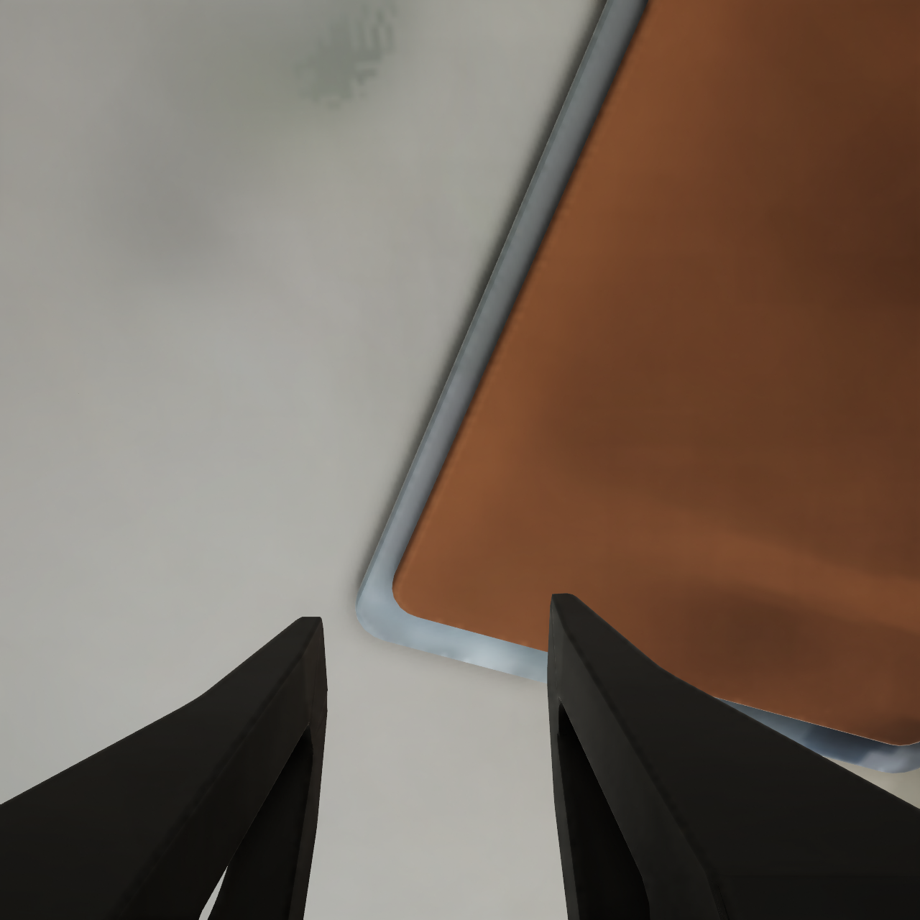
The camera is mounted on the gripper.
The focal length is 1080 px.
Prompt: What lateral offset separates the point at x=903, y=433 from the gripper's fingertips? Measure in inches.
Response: Looks like 4in right.

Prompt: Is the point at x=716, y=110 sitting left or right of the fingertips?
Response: For the point at x=716, y=110, it's right.

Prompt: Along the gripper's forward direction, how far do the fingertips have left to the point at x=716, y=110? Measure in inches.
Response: Around 3in to go.

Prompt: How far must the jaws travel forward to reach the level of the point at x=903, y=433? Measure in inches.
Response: Roughly 3in.

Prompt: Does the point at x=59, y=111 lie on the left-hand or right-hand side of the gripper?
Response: Should be left.

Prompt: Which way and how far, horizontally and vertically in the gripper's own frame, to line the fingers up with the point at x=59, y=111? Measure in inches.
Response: It's 3in left and 2in up in the gripper's frame.

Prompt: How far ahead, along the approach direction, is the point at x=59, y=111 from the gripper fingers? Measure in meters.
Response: 0.08m from the fingertips.

